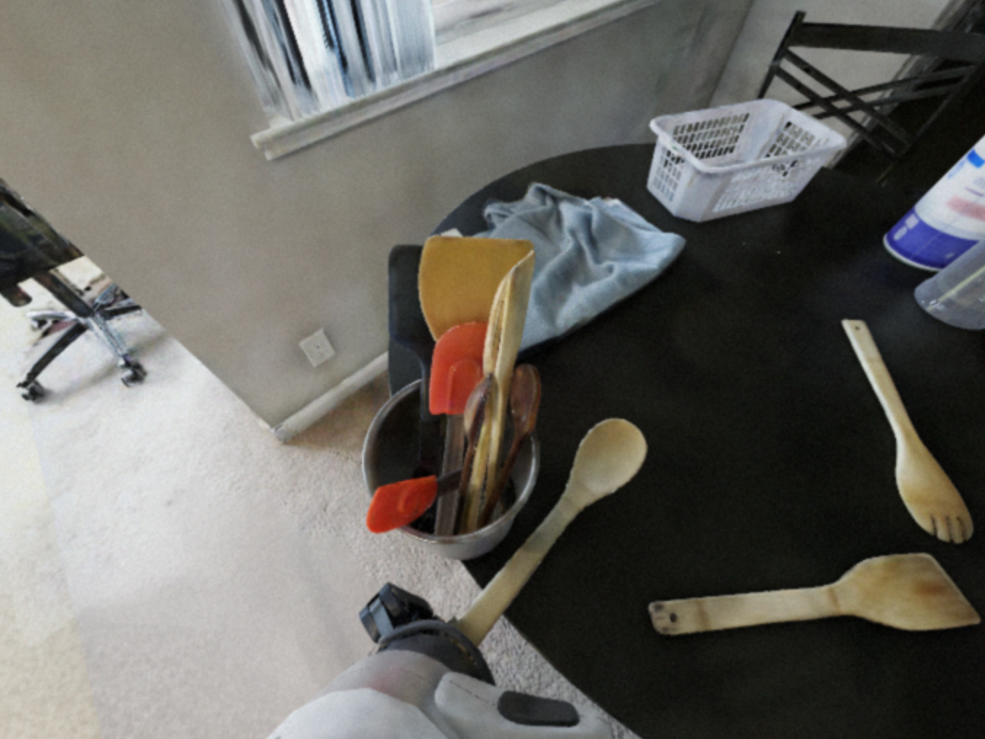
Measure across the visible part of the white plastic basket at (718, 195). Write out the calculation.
Actual span: about 21.1 cm
Opposite edges: (736, 103), (754, 209)
Span in the image = sqrt((754 - 736)^2 + (209 - 103)^2) = 108 px
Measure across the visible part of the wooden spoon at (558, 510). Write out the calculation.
Actual span: about 25.7 cm
Opposite edges: (458, 621), (635, 427)
Span in the image = sqrt((635 - 458)^2 + (621 - 427)^2) = 263 px
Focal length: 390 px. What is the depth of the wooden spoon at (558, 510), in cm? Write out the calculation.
Distance = focal length * actual span / span in the image = 390 * 25.7 / 263 = 38.1 cm
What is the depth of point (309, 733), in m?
0.116
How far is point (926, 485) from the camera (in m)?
0.428
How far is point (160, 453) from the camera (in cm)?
129.3
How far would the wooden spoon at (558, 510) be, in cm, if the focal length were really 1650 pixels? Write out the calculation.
Distance = focal length * actual span / span in the image = 1650 * 25.7 / 263 = 161.2 cm
